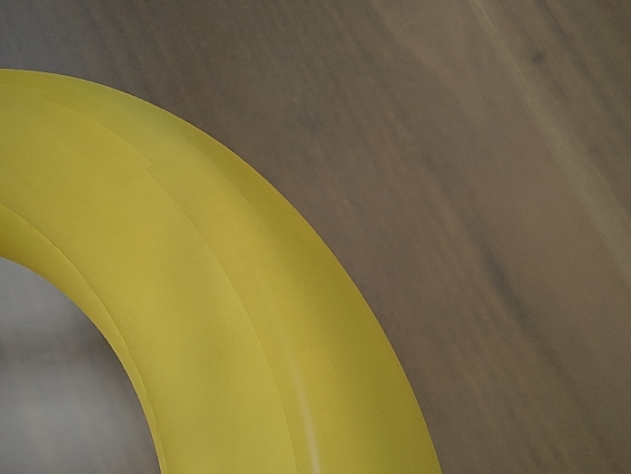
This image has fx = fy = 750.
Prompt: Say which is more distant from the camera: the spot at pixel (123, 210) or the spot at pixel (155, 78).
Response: The spot at pixel (155, 78).

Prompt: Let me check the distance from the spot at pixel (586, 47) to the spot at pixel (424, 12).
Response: 56 mm.

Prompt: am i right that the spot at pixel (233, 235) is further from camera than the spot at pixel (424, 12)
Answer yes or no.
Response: No.

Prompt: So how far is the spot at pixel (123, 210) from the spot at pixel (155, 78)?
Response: 143 mm.

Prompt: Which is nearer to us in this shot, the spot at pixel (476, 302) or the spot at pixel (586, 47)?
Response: The spot at pixel (476, 302).

